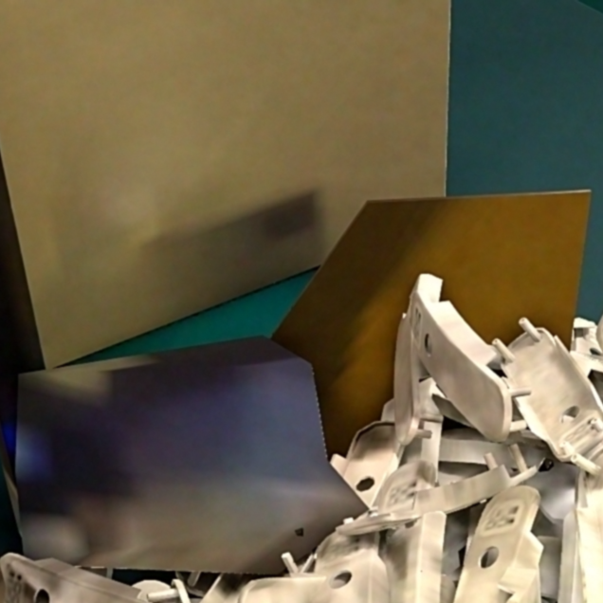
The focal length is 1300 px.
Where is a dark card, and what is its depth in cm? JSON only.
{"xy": [187, 438], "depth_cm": 50.7}
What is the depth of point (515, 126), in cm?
89.0
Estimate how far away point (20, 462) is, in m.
0.520
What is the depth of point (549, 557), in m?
0.498
